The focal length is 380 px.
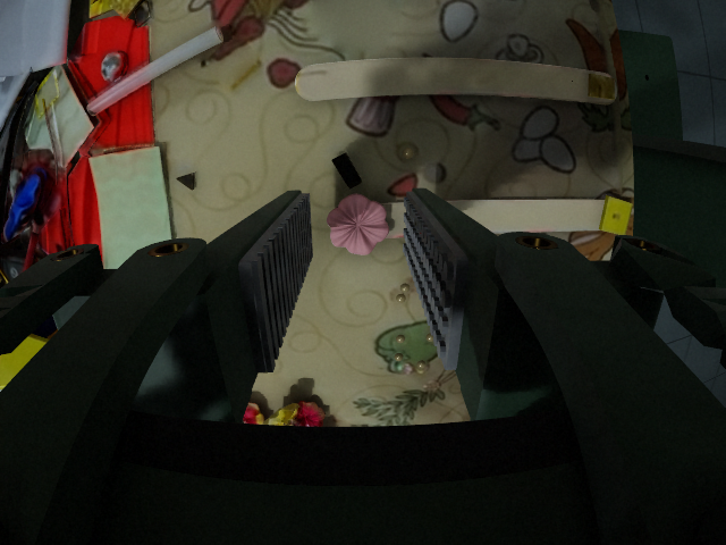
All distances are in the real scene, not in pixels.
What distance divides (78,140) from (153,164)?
4.0 cm

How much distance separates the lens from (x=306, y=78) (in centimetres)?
12.7

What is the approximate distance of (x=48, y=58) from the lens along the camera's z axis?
0.343 feet

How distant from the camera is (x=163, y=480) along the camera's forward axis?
0.02 metres

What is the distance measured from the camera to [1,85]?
10.5 cm

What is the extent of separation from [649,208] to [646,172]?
3.7 cm

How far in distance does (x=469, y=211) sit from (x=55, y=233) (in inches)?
7.43

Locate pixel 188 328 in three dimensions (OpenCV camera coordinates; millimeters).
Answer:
(-22, 7, 45)

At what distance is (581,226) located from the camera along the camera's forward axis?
5.82 inches

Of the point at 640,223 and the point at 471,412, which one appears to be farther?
the point at 640,223

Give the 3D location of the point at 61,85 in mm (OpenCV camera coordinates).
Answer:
(-135, -84, 115)

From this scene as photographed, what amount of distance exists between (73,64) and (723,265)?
449 mm

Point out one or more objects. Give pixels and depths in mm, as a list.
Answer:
- small black block (346,162): 140 mm
- red sheet (82,192): 137 mm
- glue stick (154,66): 118 mm
- wooden stick (347,83): 128 mm
- silver gem (114,59): 116 mm

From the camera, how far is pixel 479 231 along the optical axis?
0.07m

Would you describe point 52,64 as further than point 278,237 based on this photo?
Yes

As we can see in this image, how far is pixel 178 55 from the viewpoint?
0.384ft

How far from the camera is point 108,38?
11.6cm

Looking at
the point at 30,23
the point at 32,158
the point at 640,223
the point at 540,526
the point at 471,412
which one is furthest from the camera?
the point at 640,223
